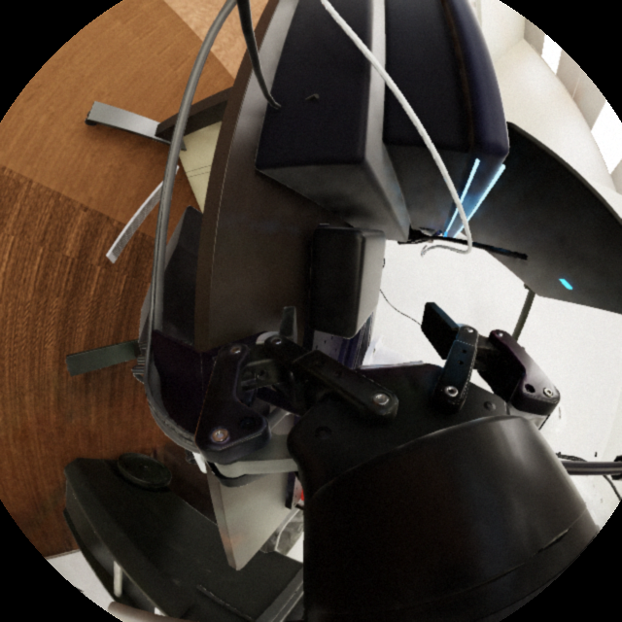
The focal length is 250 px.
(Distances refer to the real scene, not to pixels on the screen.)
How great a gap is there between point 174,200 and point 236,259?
0.91 m

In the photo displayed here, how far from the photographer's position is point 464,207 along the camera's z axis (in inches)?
8.85

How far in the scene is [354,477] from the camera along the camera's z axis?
0.04 meters

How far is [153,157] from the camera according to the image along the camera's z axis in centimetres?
66.8

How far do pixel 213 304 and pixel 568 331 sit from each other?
127.9 cm

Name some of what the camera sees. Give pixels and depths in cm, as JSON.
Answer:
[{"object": "small black box", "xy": [350, 269], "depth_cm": 20.7}]

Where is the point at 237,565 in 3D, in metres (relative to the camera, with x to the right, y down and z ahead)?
(-0.108, 0.373, 0.220)

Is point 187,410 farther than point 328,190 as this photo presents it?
No

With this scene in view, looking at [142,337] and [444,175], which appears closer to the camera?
[444,175]

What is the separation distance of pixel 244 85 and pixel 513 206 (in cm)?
26.5

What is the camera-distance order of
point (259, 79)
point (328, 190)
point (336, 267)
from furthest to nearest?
point (336, 267), point (328, 190), point (259, 79)

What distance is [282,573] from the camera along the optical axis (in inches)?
17.39

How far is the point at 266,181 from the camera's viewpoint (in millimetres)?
167

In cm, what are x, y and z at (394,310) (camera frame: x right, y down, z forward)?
(34.0, -0.2, 98.8)

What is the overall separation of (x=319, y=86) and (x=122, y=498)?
1.06 m

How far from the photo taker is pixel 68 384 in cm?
53.3

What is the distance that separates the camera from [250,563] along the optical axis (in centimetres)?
45.7

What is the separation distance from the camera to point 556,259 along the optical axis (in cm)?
18.8
